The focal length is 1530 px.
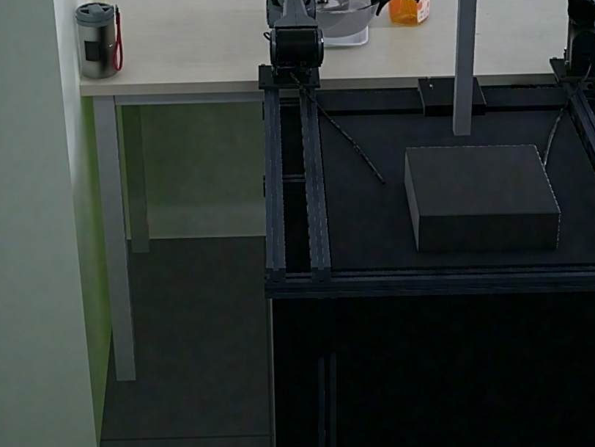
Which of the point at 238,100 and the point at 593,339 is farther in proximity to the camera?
the point at 238,100

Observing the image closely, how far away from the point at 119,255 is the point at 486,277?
1.162m

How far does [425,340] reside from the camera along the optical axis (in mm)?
2511

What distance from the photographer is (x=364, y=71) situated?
10.498ft

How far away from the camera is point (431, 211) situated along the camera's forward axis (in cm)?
249.8

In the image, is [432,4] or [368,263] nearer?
[368,263]

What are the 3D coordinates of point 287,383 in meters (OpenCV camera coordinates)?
(-0.016, 0.265, 2.544)

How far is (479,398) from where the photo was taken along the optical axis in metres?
2.571

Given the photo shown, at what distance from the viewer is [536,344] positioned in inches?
99.30

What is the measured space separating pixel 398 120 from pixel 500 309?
61.7cm

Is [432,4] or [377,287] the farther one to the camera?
[432,4]

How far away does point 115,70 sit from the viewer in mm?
3193

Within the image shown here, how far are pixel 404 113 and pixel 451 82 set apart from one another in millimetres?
141

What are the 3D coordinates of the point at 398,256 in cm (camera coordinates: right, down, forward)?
(16.5, 5.4, 251.0)

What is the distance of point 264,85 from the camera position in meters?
3.066

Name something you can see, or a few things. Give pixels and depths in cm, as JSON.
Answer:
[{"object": "flask", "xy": [91, 17], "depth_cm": 311.2}, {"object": "box", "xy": [470, 197], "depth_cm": 254.2}]

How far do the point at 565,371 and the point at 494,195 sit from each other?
12.43 inches

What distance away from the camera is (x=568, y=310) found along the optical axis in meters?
2.492
